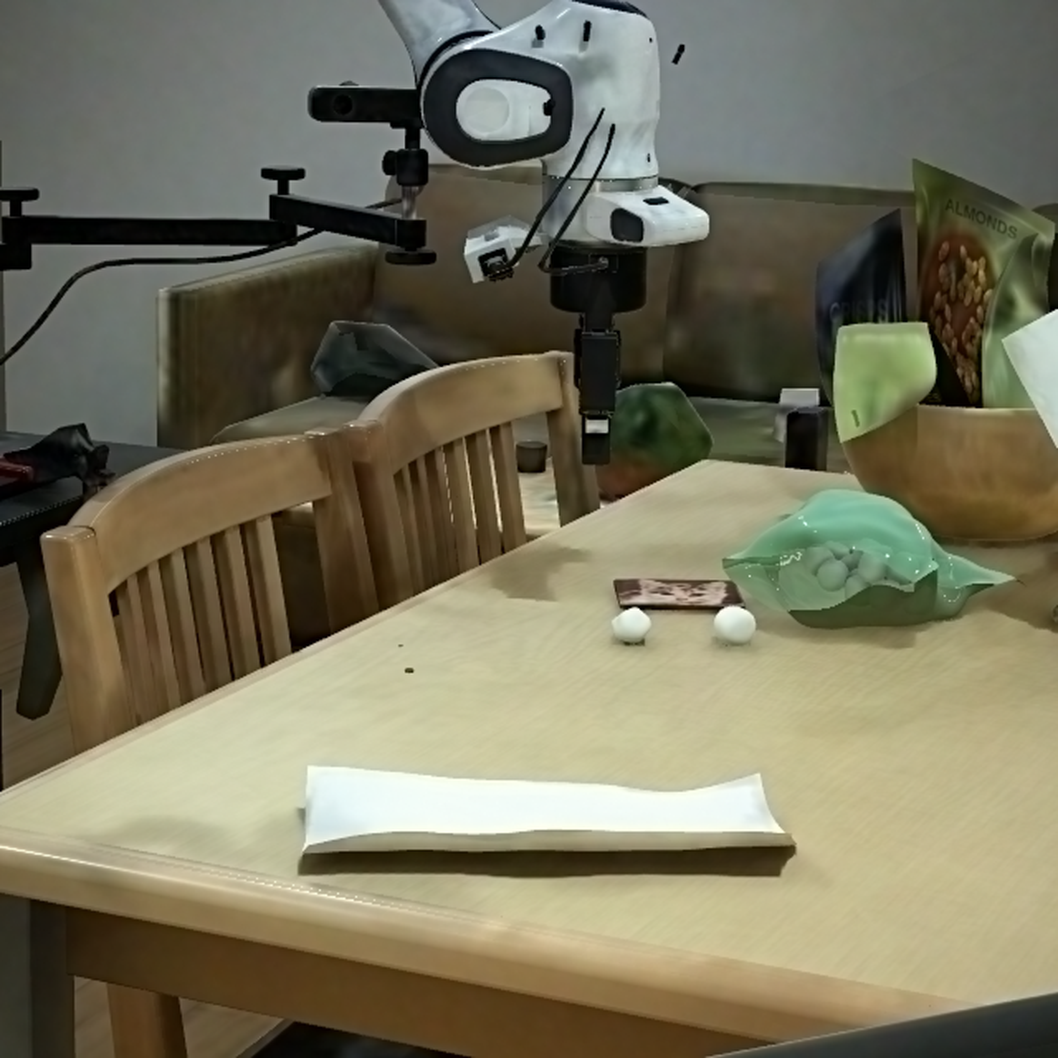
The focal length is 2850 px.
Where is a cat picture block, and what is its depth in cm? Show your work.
Position in the image: (647, 599)
Opposite edges: (617, 594), (740, 594)
Size in pixels = 740 − 617 = 123 px
Actual size ≈ 9.8 cm
Depth = focal length × actual size / size in pixels = 2850 × 9.8 / 123 = 227.1 cm
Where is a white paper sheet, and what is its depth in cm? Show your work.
Position in the image: (729, 815)
Opposite edges: (306, 809), (768, 809)
Size in pixels = 768 − 306 = 462 px
Actual size ≈ 28.0 cm
Depth = focal length × actual size / size in pixels = 2850 × 28.0 / 462 = 172.7 cm
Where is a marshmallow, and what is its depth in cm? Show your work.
Position in the image: (738, 632)
Opposite edges: (714, 626), (755, 626)
Size in pixels = 755 − 714 = 41 px
Actual size ≈ 3.2 cm
Depth = focal length × actual size / size in pixels = 2850 × 3.2 / 41 = 222.4 cm
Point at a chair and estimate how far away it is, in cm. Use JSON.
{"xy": [111, 541], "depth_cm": 207.6}
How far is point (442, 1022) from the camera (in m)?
1.635
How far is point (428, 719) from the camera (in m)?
1.938
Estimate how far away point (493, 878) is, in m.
1.632
